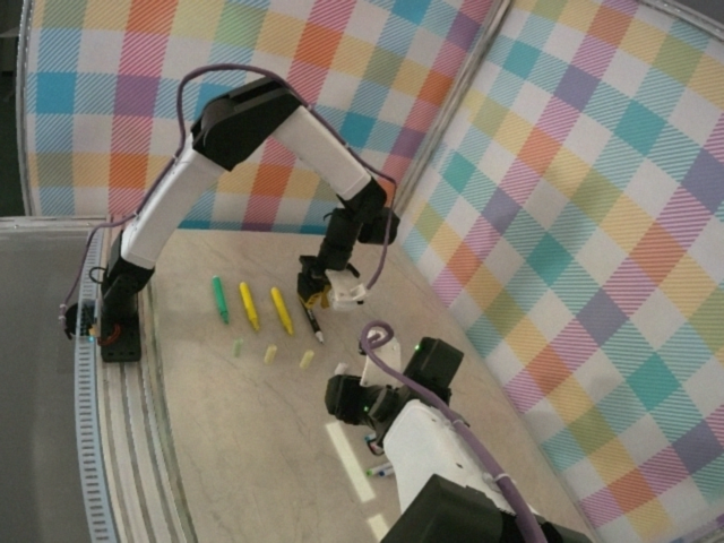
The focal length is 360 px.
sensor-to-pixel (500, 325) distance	833 mm
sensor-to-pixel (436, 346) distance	390 mm
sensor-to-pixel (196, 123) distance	411 mm
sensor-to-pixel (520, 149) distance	768 mm
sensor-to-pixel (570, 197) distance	675 mm
